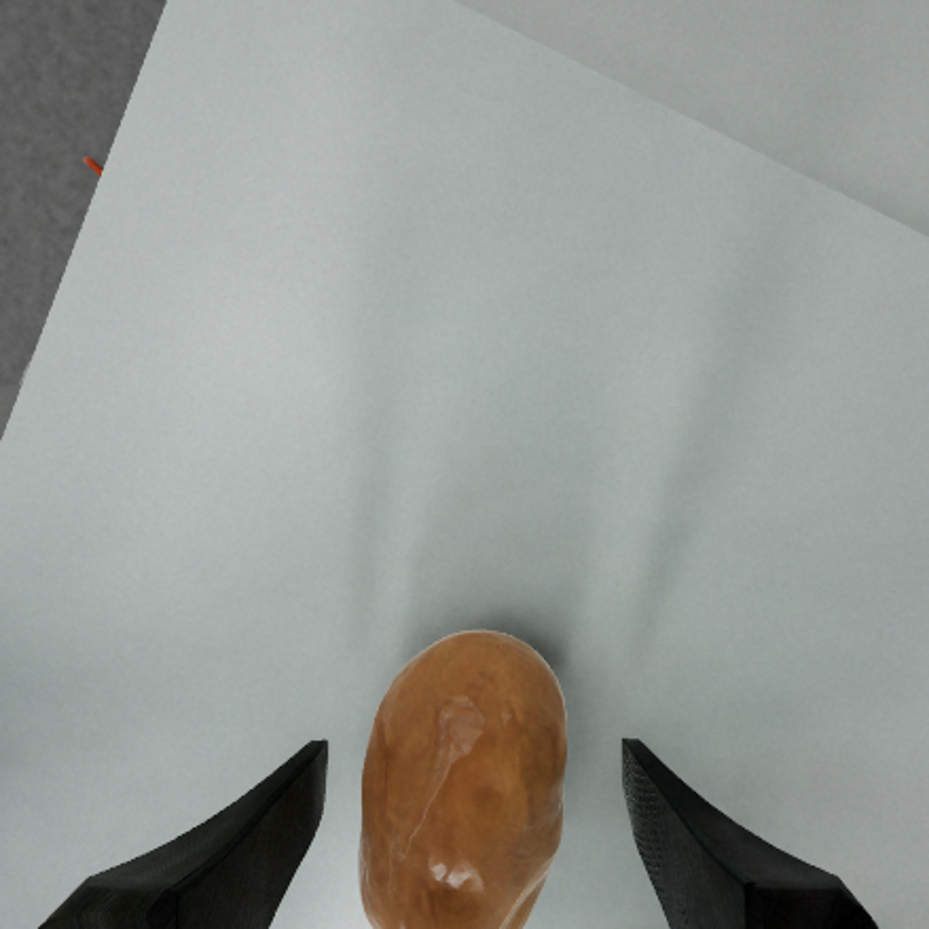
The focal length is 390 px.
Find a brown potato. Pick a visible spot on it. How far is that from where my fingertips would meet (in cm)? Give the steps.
Where the fingertips would meet: pixel (472, 768), depth ≈ 13.7 cm
Brown potato: pixel (447, 805), depth ≈ 10.2 cm
Forward = object depth - fingertip depth = 10.2 - 13.7 = -3.5 cm
Right of the fingertips ≈ -0.5 cm
Down from the fingertips ≈ -2.0 cm
Straight-line distance = √(forward² + right² + down²) = √((-3.5)² + (-0.5)² + (-2.0)²) = 4.1 cm
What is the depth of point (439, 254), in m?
0.14
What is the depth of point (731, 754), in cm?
15.9
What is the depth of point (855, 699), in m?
0.16
